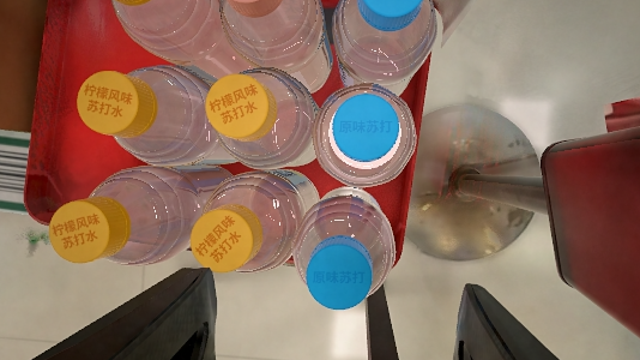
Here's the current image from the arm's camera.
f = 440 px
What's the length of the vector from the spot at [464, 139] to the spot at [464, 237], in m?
About 0.232 m, straight-line.
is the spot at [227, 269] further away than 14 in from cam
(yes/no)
No
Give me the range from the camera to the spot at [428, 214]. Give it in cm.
It's about 103.4 cm away.
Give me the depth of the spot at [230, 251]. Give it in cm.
That's 20.5 cm.
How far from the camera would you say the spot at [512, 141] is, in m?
Somewhere near 1.016 m.
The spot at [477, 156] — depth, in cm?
Maybe 101.2 cm.
